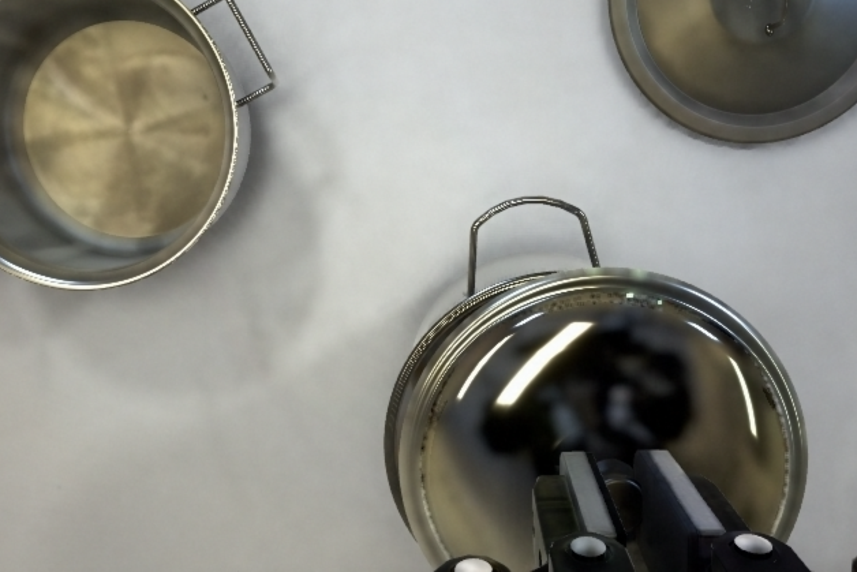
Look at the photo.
Query: If the gripper moves 8 in in the direction it points, is it still short of the open silver pot at (104, 134), or not? True or false?
Result: false
Query: gripper has to go right for the open silver pot at (104, 134)? True or false?
Result: false
Query: What vertical jog, in the end effector's frame, puts the fingertips in line with the open silver pot at (104, 134) in inches? Leave out the unit. Positive means down.
Result: -3.1
